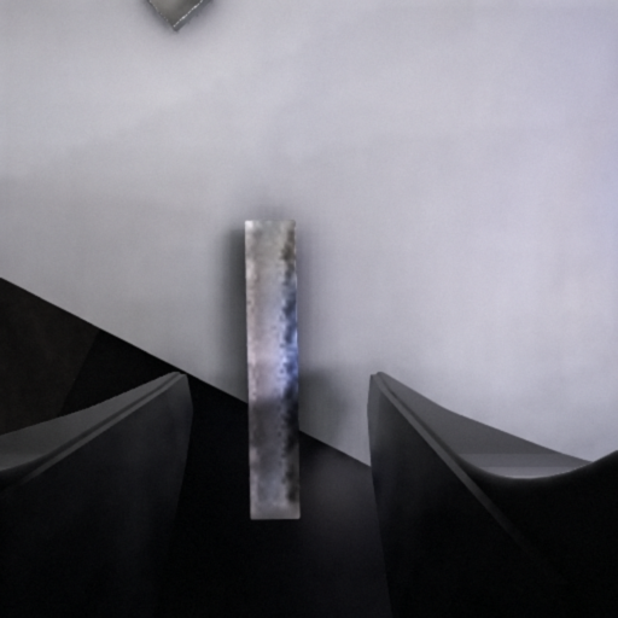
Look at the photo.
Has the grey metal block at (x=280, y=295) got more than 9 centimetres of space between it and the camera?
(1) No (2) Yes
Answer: 2
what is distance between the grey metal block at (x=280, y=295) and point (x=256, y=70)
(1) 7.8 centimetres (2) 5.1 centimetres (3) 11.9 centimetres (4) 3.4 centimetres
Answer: 2
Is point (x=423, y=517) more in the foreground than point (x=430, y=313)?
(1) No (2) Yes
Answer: 2
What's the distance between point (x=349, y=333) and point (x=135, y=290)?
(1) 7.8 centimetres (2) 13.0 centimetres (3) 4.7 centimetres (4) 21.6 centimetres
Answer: 3
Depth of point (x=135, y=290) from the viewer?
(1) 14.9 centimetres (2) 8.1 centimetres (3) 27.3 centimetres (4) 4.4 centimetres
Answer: 1
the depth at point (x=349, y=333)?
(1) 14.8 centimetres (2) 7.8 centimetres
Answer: 1
